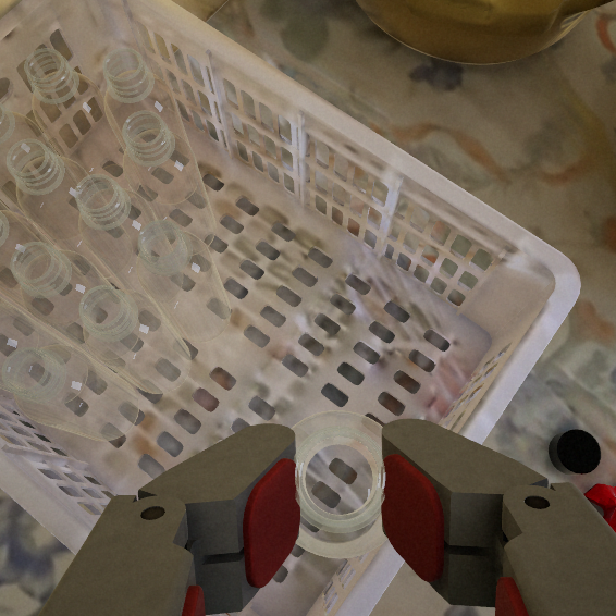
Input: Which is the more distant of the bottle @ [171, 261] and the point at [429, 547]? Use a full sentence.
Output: Ranking the bottle @ [171, 261] and the point at [429, 547] by depth, the farther comes out as the bottle @ [171, 261].
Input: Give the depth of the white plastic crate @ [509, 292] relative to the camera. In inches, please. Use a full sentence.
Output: The depth at the white plastic crate @ [509, 292] is 18.5 inches.
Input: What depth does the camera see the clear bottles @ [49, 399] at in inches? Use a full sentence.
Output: Seen from the camera, the clear bottles @ [49, 399] lie at a depth of 15.4 inches.
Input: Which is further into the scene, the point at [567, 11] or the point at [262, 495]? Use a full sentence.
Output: Ranking the point at [567, 11] and the point at [262, 495] by depth, the farther comes out as the point at [567, 11].
